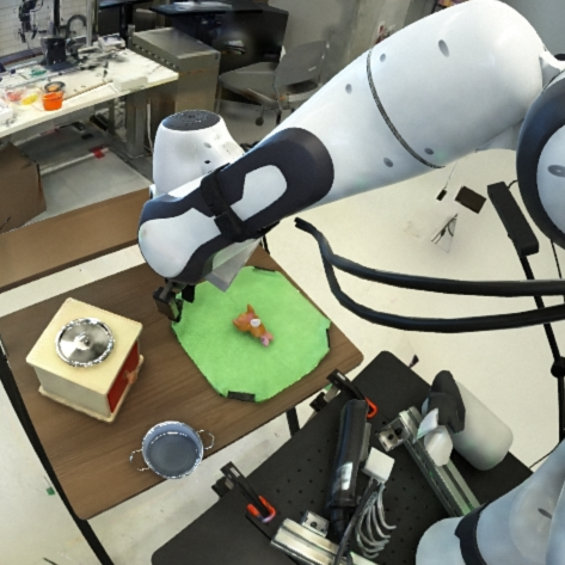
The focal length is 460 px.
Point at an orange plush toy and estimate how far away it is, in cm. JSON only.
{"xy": [246, 321], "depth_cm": 90.2}
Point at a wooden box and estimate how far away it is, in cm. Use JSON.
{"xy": [104, 380], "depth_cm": 67.0}
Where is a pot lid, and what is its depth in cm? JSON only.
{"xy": [77, 338], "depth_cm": 70.5}
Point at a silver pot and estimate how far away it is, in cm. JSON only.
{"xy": [159, 444], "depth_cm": 72.2}
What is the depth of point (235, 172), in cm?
36.5
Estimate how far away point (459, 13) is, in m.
0.248
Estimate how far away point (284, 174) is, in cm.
34.0
